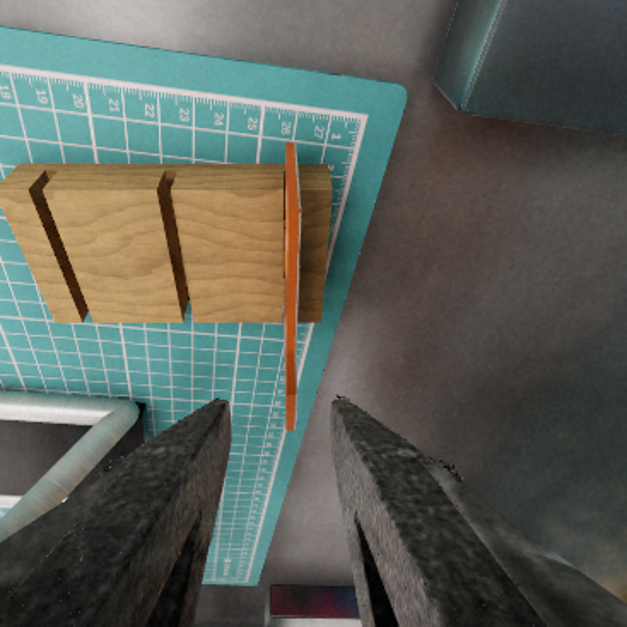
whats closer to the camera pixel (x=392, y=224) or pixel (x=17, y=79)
pixel (x=17, y=79)
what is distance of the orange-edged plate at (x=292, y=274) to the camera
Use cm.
around 10.8 cm
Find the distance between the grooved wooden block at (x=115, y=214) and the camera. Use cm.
around 12.3 cm
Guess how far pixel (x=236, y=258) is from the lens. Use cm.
around 13.8 cm
